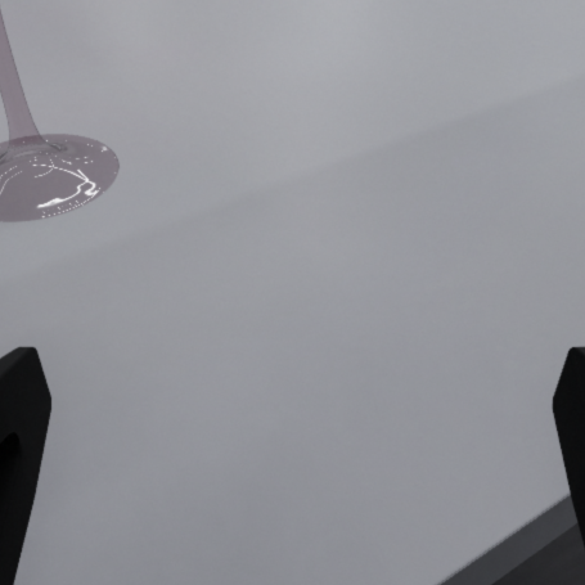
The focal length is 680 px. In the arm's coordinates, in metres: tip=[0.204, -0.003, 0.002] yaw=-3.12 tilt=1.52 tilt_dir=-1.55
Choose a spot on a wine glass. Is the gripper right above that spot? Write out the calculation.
Wine glass: pixel (48, 166)
Spot straight below the gripper: (295, 563)
Error right in the image ≈ -0.102 m
Error up in the image ≈ 0.173 m
Image right, in the arm's axes = (cos(yaw), sin(yaw)) = (cos(-3.12), sin(-3.12)) = (-1.000, -0.022)
Image up, in the arm's axes = (-sin(yaw), cos(yaw)) = (0.022, -1.000)
Move = error right · image right + error up · image up = -0.102 · (-1.000, -0.022) + 0.173 · (0.022, -1.000) = (0.106, -0.171) m
New position = tip + move = (0.204, -0.003) + (0.106, -0.171) = (0.310, -0.174) m
Length of the move = √(0.106² + (-0.171)²) = 0.201 m
Lined up (within 0.02 m)? 0.201 ≥ 0.02, so no
